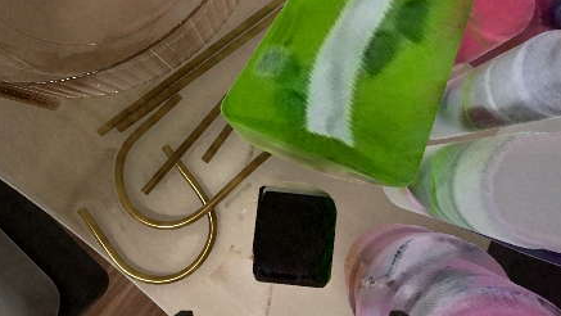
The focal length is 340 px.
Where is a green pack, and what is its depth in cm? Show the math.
Location: (381, 85)
Endpoints: (264, 35), (442, 94)
Size in the image = sqrt((442 - 264)**2 + (94 - 35)**2) = 188 px
True size ~ 8.0 cm
Distance = focal length * true size / size in the image = 340 * 8.0 / 188 = 14.5 cm
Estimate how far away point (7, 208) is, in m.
0.40
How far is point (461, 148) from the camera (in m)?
0.14
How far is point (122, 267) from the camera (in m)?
0.22
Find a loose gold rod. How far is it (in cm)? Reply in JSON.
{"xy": [204, 122], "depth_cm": 22.1}
